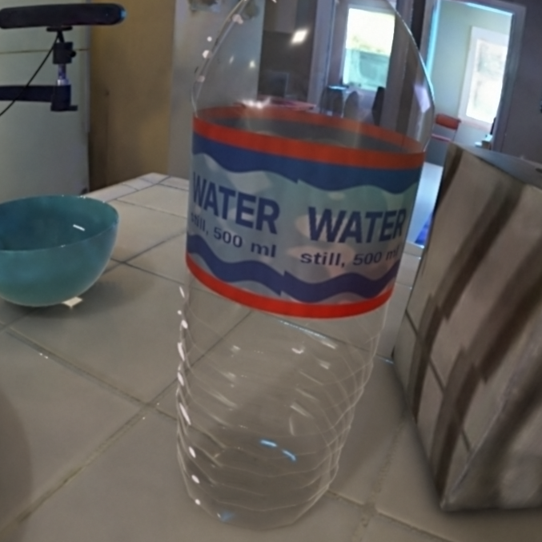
* **distance from the striped tissue box at 538,401 to the clear water bottle at 300,146 (m):** 0.126
* **the striped tissue box at 538,401 observed depth (m):** 0.147
* **range offset the spot at 405,427 behind the clear water bottle at 300,146 (m):** 0.126
* **the small blue container at 64,238 distance from viewpoint (m):** 0.314
* **closer to viewer the spot at 120,281 vs the spot at 466,343:** spot at 466,343
* **distance camera to the spot at 526,529 (m):** 0.167
* **nearer item, the spot at 517,204 vs the spot at 67,234:** spot at 517,204
